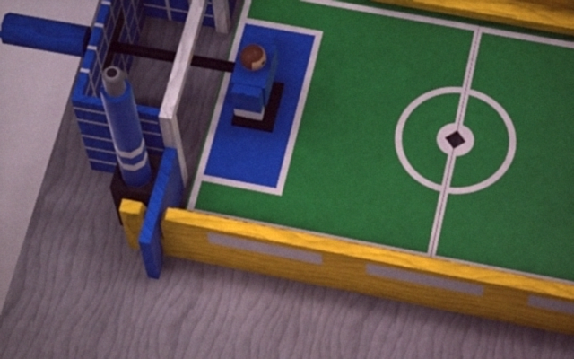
Q1. What is the distance between the camera and the blue keeper located at (247, 86)?
A: 37.9 cm
B: 82.8 cm
A1. B

Q2. What is the distance between the camera and the point at (443, 345)?
A: 82.1 cm
B: 140.2 cm
C: 28.1 cm
D: 48.0 cm
A2. A

Q3. What is the distance between the camera and the point at (288, 240)?
A: 210.1 cm
B: 80.3 cm
C: 129.8 cm
D: 49.6 cm
A3. B

Q4. What is the distance between the camera and the striped blue cylinder located at (122, 91)?
A: 109.8 cm
B: 74.9 cm
A4. B

Q5. What is the distance between the camera and the point at (4, 337)?
A: 145.3 cm
B: 83.0 cm
A5. B

Q6. What is the distance between the camera and the side board located at (387, 263)?
A: 127.8 cm
B: 79.7 cm
C: 204.9 cm
A6. B

Q7. distance the side board located at (387, 263) and the striped blue cylinder located at (122, 91)
A: 8.0 cm
B: 14.1 cm
A7. B

